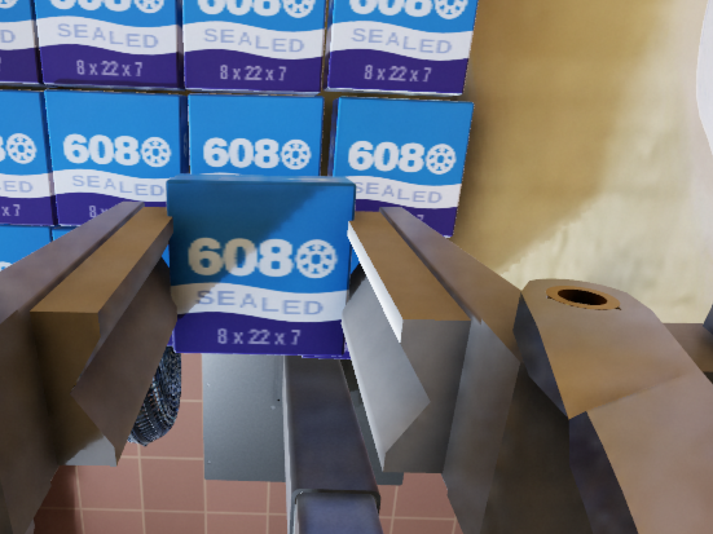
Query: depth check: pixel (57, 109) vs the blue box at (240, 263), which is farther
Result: pixel (57, 109)
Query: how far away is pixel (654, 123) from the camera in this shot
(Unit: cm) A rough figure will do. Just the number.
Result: 17
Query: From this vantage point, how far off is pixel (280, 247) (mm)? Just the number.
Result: 102
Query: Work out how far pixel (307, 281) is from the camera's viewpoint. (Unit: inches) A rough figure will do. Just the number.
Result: 4
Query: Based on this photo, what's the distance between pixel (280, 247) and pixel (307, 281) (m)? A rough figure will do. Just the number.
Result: 0.01
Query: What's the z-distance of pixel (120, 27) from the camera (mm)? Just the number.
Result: 130
